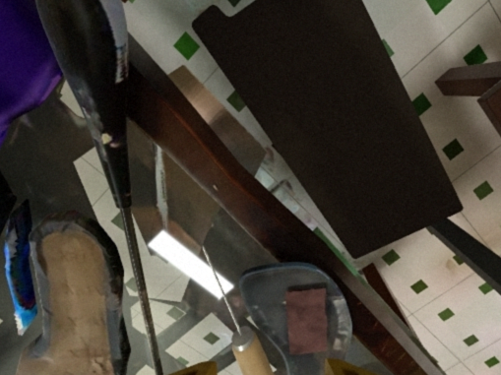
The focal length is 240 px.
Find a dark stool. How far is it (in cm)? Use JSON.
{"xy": [361, 184], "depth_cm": 38.6}
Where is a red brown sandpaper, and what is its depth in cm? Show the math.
Location: (311, 308)
Edges: (287, 322), (326, 320)
Size in the image = sqrt((326 - 287)^2 + (322 - 320)^2) = 39 px
Actual size: about 3.1 cm
Depth = focal length * actual size / size in the image = 240 * 3.1 / 39 = 19.1 cm
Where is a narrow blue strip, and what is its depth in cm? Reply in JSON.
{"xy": [14, 235], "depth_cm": 16.5}
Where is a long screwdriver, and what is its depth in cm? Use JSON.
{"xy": [83, 11], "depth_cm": 11.1}
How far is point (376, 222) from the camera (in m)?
0.41
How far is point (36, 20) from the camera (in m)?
0.12
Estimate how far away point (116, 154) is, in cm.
14.3
